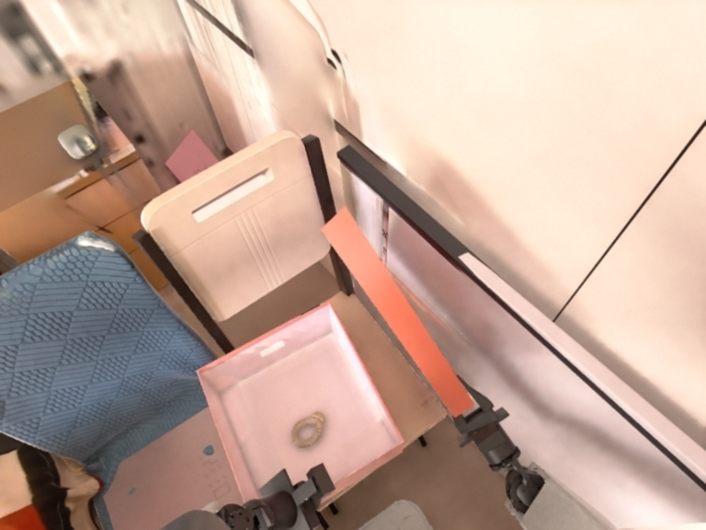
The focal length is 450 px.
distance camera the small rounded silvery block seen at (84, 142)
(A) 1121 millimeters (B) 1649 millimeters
(A)
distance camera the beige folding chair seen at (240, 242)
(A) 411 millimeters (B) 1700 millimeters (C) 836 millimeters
(C)
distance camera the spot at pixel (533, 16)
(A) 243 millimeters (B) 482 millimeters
(B)
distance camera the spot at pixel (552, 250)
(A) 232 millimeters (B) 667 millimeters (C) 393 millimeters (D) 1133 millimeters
(B)
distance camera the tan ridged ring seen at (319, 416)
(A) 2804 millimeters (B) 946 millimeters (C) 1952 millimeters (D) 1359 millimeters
(B)
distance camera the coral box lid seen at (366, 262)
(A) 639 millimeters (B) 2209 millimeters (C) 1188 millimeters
(A)
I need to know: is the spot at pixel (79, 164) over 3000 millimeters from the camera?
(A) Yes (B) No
(B)
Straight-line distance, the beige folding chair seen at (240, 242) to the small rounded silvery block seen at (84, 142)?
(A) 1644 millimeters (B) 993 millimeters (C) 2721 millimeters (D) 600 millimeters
(D)
